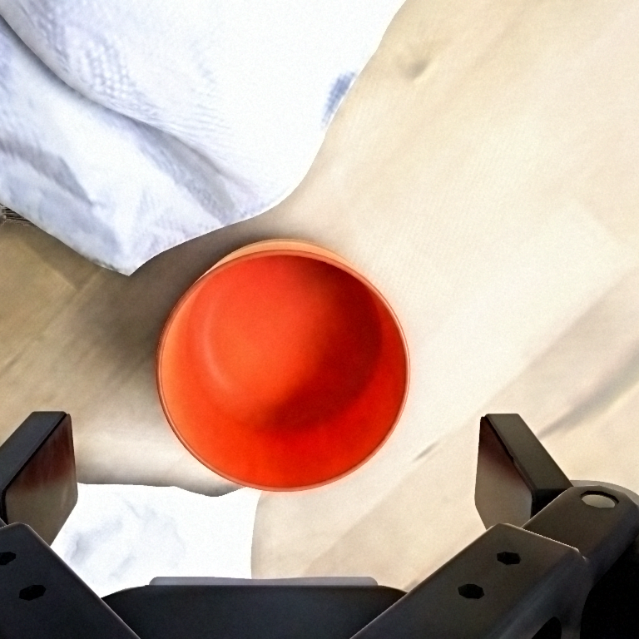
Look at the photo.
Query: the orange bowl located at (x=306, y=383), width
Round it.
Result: roughly 8 cm
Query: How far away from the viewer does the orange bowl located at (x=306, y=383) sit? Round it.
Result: roughly 27 cm
